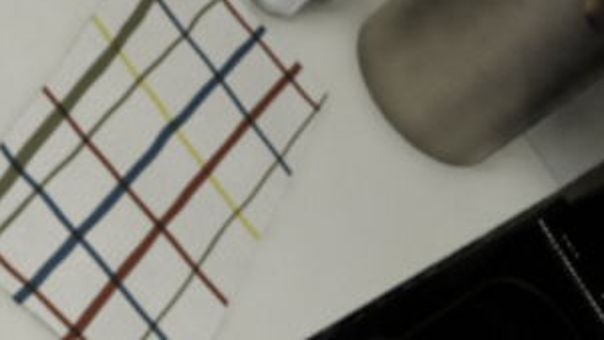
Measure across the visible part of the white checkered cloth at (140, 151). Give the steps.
True span ≈ 14.3 cm
Edges: (44, 84), (259, 236)
Span in pixels = √((259 - 44)² + (236 - 84)²) = 263 px
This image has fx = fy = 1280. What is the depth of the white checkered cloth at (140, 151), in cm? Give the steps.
Depth = focal length × true span / span in pixels = 1280 × 14.3 / 263 = 69.6 cm
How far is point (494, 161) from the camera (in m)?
0.88
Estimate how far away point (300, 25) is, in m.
0.82
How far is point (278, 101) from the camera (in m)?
0.77
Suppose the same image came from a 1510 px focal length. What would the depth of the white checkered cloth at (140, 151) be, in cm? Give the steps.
Depth = focal length × true span / span in pixels = 1510 × 14.3 / 263 = 82.1 cm
